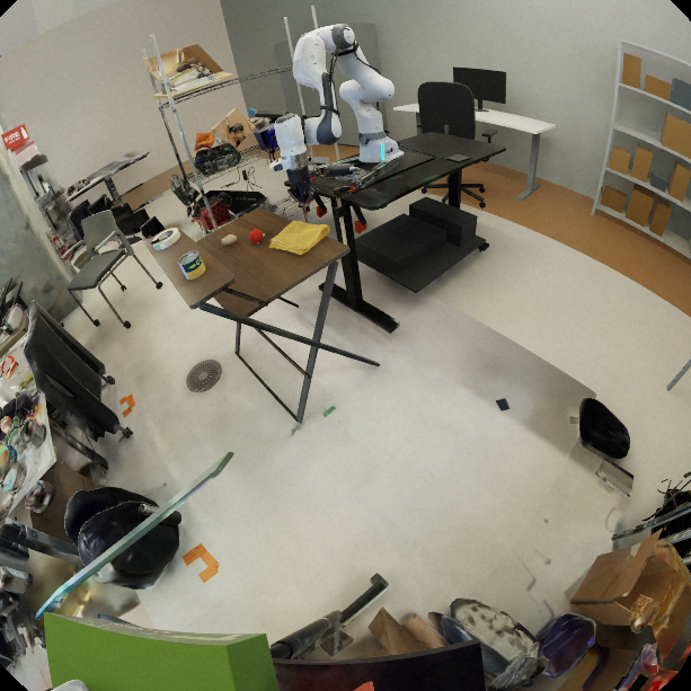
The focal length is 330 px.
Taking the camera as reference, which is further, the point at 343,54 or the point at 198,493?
the point at 198,493

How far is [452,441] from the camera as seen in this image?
128.2 cm

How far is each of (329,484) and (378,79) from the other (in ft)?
5.418

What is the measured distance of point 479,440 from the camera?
1263 mm

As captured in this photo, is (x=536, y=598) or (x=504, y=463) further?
(x=504, y=463)

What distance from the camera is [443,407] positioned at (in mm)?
1394

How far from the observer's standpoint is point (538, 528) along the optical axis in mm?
968

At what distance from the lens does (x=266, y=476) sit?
128.8 centimetres

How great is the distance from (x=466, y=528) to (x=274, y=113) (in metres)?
1.999

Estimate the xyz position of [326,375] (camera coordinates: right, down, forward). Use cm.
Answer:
(-9.4, 15.0, 159.8)

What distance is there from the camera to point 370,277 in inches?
80.90

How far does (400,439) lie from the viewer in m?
1.328

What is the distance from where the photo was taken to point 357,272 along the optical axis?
1.616 m

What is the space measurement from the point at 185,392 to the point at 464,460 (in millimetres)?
1454

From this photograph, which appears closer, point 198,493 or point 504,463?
point 504,463

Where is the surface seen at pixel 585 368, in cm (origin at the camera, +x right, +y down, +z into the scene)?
(126.0, 12.3, 138.2)

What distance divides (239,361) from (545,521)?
1678 millimetres
